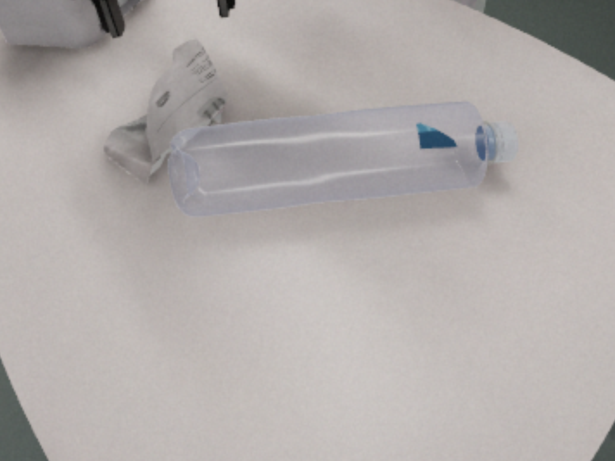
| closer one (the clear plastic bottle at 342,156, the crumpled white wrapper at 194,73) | The clear plastic bottle. |
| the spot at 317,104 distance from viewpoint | 39.8 cm. |
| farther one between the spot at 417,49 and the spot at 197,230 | The spot at 417,49. |
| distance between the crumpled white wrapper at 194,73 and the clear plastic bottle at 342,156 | 19.4 cm. |
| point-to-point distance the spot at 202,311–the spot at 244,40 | 31.7 cm. |
